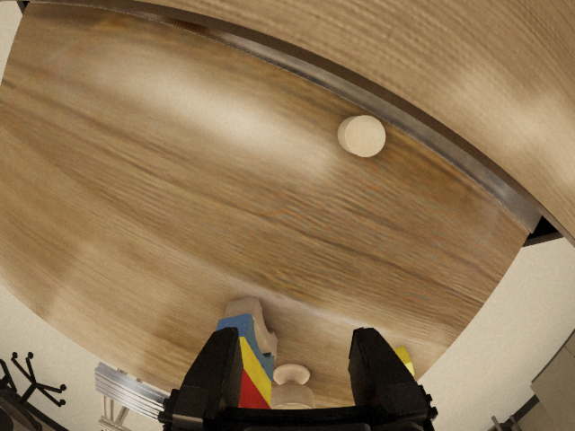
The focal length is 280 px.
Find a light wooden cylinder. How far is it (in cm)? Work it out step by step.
Pixel: (367, 144)
Edges: (361, 114), (361, 157)
Size in pixels = 157 − 114 = 43 px
True size ≈ 2.9 cm
Distance = focal length × true size / size in pixels = 280 × 2.9 / 43 = 18.9 cm
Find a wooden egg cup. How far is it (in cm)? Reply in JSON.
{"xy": [295, 389], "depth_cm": 24.2}
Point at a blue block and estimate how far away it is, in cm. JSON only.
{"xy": [243, 330], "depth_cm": 20.1}
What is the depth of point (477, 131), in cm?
8.0
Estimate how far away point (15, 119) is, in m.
0.20
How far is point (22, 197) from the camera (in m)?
0.22
